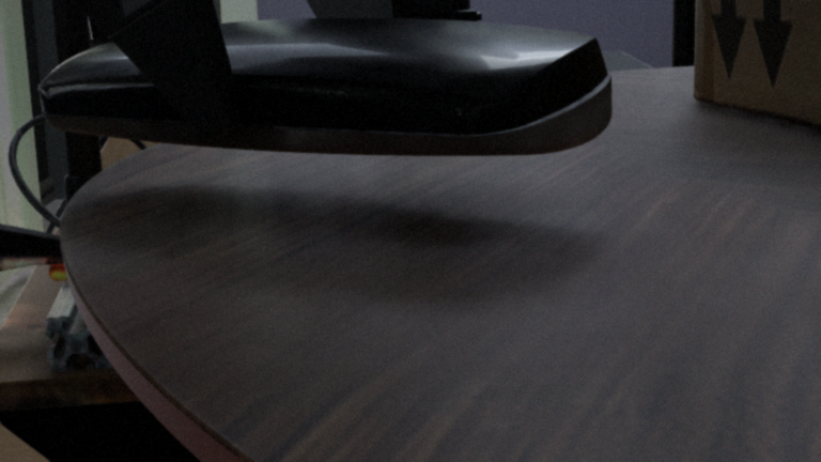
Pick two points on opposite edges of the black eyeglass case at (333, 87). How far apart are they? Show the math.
True span ≈ 15.7 cm
Edges: (38, 87), (611, 87)
Span in the image = 611 - 38 = 573 px
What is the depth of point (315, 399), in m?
0.218
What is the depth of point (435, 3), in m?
0.864
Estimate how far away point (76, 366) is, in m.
0.866
